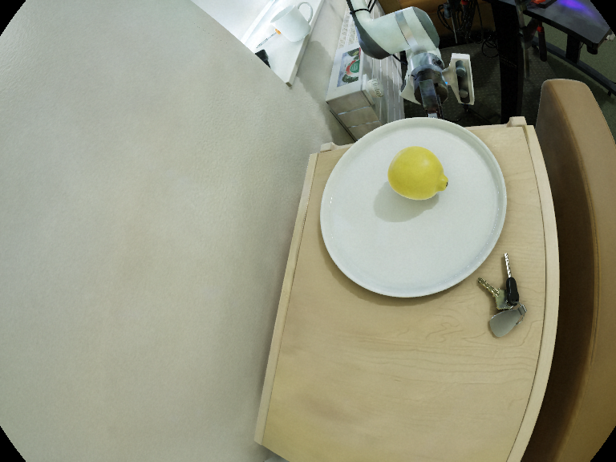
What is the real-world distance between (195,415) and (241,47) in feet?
2.441

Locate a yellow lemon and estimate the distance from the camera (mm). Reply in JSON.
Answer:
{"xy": [427, 178], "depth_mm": 259}

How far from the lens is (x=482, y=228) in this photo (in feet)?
0.812

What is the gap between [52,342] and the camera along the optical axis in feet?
0.587

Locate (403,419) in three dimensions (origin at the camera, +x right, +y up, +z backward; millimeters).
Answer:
(116, -228, -228)

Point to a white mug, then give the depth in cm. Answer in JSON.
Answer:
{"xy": [291, 27], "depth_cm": 55.7}

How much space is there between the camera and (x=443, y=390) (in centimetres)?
21.8

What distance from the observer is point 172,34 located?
1.004ft

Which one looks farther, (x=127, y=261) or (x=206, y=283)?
(x=206, y=283)

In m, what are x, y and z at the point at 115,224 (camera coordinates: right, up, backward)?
(-0.262, 0.009, -0.271)

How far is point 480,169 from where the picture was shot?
0.873ft

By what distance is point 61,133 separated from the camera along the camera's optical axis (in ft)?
0.642

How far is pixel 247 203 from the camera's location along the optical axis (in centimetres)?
46.7

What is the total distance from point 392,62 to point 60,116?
50.19 inches

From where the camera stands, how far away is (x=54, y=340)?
18.2 centimetres

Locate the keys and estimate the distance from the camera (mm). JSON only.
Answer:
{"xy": [506, 324], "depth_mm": 198}

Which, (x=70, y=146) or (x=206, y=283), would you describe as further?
(x=206, y=283)

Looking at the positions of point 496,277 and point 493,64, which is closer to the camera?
point 496,277

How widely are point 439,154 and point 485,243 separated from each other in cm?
14.1

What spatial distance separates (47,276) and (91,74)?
0.283m
